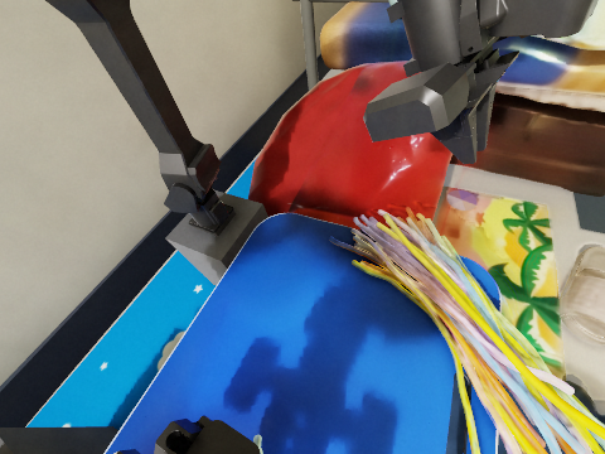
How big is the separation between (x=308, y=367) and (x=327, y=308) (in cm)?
8.0

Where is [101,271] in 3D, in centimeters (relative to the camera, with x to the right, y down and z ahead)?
(-44.7, 10.0, 60.2)

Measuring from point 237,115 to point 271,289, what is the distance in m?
0.641

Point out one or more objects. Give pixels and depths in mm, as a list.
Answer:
- long orange tube (451, 328): 305 mm
- beige slipper (600, 308): 477 mm
- straight yellow pipe cleaner (571, 410): 220 mm
- pale pink pipe cleaner (425, 289): 332 mm
- long light blue tube (512, 372): 260 mm
- long yellow tube (472, 426): 257 mm

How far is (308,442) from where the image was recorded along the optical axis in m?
0.285

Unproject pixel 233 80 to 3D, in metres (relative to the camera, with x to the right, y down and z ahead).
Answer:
(-0.199, -0.434, 0.774)

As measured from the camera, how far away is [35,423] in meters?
0.549

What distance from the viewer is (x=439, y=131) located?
0.741ft

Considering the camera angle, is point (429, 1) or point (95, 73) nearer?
point (429, 1)

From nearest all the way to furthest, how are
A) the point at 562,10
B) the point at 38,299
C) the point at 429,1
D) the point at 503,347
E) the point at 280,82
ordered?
1. the point at 562,10
2. the point at 429,1
3. the point at 503,347
4. the point at 38,299
5. the point at 280,82

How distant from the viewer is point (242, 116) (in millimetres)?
855

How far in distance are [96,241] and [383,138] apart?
25.00 inches

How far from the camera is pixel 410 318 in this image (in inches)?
13.44

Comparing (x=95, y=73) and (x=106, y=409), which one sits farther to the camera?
(x=106, y=409)

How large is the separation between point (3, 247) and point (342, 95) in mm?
667

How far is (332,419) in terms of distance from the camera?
0.293 m

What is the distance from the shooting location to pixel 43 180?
46.6cm

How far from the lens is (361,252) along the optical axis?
1.328 ft
